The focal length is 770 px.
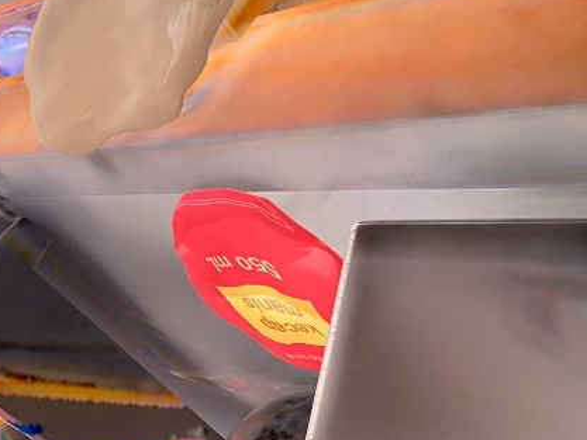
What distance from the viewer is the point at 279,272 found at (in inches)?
13.67

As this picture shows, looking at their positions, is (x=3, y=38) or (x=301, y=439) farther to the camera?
(x=3, y=38)

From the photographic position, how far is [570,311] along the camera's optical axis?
206 mm

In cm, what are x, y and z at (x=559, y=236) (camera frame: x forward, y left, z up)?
(21.5, -7.6, -0.5)

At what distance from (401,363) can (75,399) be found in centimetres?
33.3

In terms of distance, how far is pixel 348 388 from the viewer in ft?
0.817

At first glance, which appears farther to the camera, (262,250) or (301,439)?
(301,439)

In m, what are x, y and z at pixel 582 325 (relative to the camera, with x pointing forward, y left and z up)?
(0.202, -0.078, -0.028)

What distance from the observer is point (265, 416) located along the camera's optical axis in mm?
484

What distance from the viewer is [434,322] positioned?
23.5 cm

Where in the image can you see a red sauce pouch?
(276, 302)

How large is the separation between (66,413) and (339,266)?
264mm

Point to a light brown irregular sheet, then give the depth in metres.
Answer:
(110, 70), 0.368 metres

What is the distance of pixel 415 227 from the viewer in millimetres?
252

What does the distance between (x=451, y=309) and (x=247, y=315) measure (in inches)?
7.69

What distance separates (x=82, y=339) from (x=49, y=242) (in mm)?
74

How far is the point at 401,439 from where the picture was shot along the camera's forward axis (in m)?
0.229

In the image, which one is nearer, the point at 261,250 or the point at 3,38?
the point at 261,250

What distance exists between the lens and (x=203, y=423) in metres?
0.590
